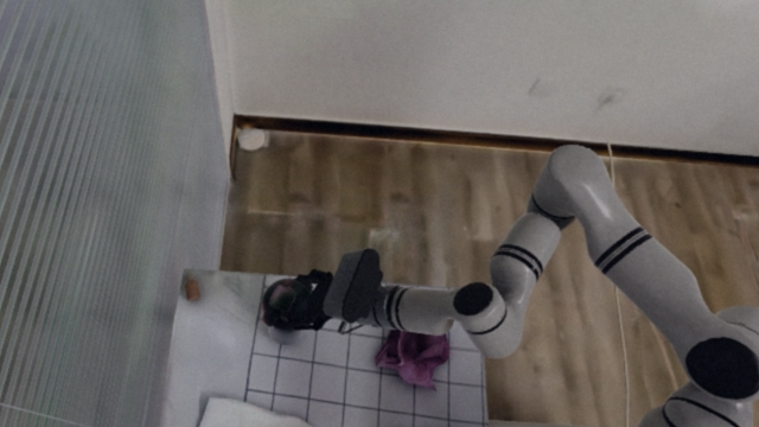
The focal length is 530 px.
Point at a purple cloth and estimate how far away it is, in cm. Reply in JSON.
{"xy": [429, 350], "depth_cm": 103.8}
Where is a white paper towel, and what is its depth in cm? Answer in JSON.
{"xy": [230, 426], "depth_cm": 98.1}
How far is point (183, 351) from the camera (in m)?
1.05
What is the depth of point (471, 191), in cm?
213.3
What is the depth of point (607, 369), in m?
1.86
